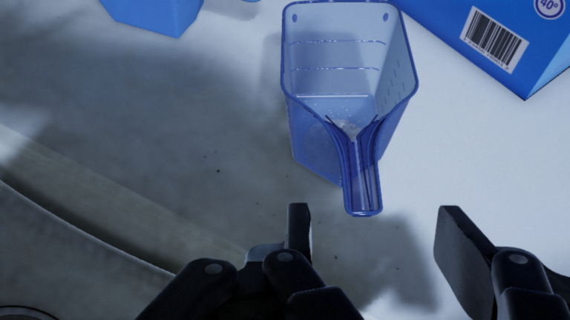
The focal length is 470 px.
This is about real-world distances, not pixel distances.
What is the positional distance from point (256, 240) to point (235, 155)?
0.05 meters

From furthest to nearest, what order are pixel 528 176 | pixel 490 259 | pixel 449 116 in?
pixel 449 116
pixel 528 176
pixel 490 259

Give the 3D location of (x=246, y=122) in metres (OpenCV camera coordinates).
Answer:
(-0.024, -0.023, 0.292)

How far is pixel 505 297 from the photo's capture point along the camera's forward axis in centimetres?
10.1

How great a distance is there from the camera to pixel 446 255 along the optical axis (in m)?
0.16

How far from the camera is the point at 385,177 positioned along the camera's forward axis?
27.1 centimetres

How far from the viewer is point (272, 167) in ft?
0.90

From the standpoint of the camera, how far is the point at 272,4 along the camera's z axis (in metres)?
0.35

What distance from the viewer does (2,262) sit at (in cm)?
28.8

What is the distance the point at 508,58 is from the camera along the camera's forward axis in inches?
11.53

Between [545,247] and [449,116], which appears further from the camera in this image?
[449,116]

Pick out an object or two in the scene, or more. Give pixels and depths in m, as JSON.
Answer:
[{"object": "dark blue scoop", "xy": [319, 51], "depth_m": 0.278}]

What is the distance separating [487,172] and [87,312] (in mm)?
247

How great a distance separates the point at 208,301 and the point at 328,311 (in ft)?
0.10

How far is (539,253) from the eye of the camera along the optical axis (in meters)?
0.25

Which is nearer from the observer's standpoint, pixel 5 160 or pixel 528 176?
pixel 528 176

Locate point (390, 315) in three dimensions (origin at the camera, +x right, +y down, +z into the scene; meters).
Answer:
(0.054, 0.079, 0.237)

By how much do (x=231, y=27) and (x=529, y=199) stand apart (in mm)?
223
